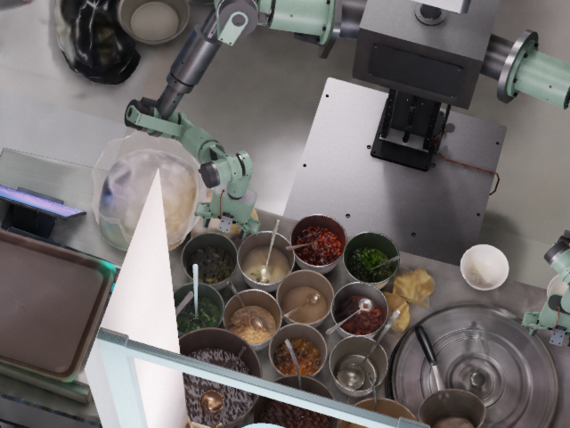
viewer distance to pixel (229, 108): 461 centimetres
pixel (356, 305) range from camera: 351 centimetres
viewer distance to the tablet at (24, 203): 345 centimetres
